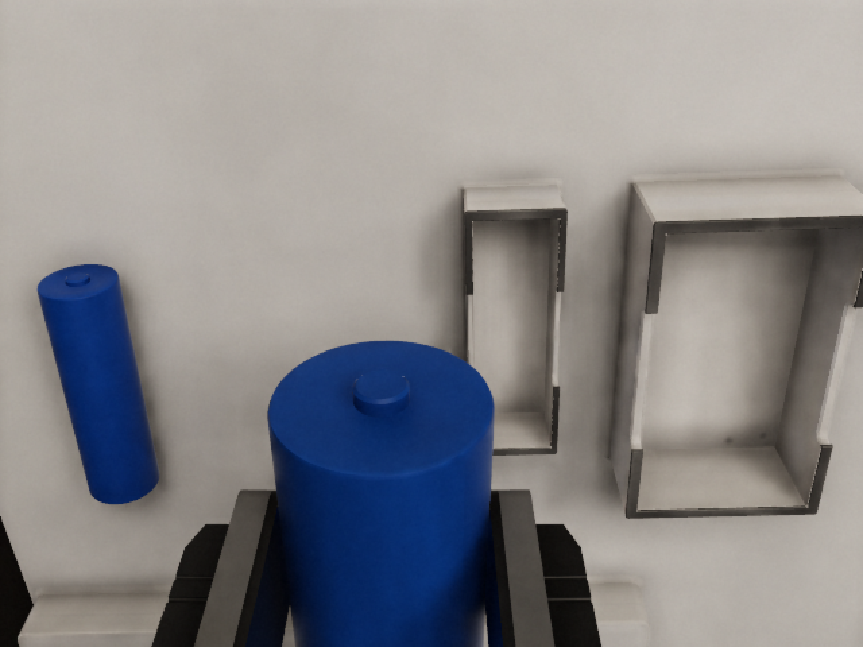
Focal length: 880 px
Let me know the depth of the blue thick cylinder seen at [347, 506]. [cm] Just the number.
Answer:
11.8
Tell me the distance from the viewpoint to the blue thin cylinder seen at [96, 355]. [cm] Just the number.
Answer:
16.8
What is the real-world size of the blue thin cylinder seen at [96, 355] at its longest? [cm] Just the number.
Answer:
5.2
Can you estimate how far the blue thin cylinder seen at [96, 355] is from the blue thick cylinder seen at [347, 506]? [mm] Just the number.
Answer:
75
